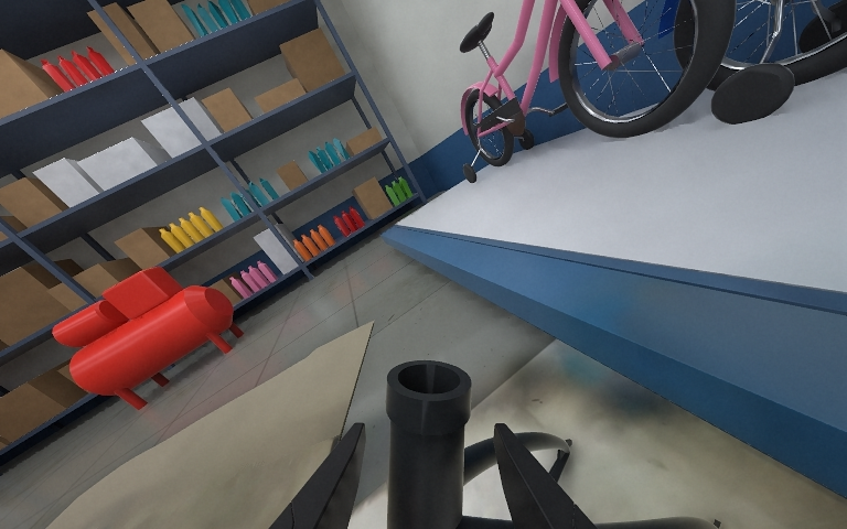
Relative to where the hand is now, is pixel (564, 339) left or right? right
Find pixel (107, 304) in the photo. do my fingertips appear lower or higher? lower
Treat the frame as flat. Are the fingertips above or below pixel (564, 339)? below
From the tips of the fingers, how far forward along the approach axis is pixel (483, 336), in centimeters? around 37.3 centimeters
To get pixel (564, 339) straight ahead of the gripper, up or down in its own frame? down
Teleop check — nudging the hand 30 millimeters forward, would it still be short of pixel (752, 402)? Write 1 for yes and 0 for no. 1
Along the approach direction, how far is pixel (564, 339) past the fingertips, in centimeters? around 20.9 centimeters
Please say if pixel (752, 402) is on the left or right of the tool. right
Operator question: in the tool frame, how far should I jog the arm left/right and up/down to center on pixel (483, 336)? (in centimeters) right 12.0 centimeters / down 17.5 centimeters
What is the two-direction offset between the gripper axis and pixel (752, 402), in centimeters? right 20.9 centimeters / down 3.2 centimeters
